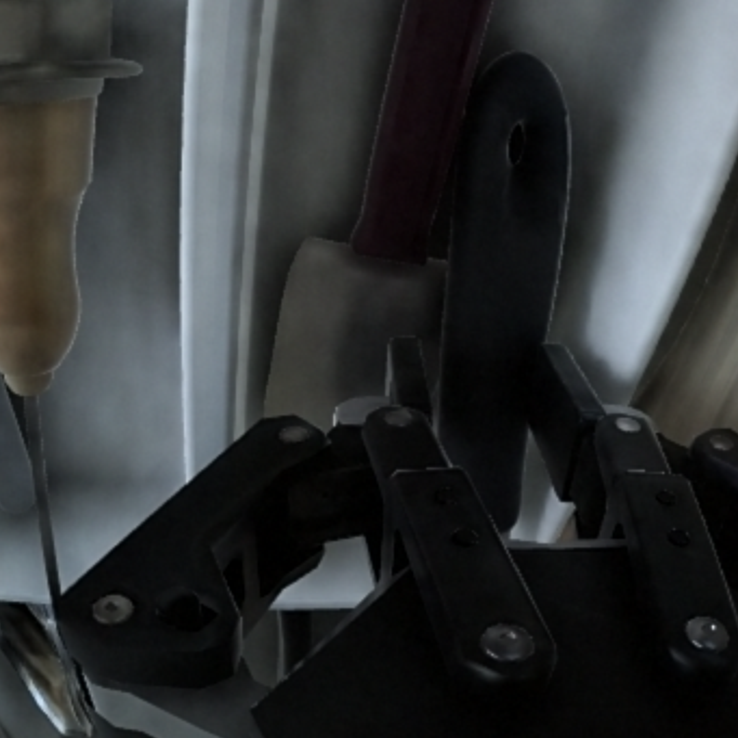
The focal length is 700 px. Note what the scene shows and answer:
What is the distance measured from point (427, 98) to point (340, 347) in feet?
0.216

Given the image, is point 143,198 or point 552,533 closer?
point 143,198

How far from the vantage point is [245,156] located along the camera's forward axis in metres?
0.112

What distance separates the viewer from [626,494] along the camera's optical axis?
0.329ft

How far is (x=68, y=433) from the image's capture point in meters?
0.199

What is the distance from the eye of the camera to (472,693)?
0.230 feet

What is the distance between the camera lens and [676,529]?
9.1 cm

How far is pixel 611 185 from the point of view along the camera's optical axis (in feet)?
0.519

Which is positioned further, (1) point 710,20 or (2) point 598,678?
(1) point 710,20

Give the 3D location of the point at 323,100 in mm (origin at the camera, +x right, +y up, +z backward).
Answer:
(-10, 59, -147)

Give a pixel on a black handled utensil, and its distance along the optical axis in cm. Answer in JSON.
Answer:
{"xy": [485, 317], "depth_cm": 15.7}

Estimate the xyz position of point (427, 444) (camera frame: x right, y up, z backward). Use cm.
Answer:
(1.0, -1.3, -11.6)

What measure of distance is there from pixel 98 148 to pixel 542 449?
0.405 ft

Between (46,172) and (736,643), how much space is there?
13.2 centimetres

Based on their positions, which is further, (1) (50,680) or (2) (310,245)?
(1) (50,680)

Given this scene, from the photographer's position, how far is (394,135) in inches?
5.69

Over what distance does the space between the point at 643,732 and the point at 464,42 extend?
5.02 inches

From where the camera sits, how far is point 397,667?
76mm
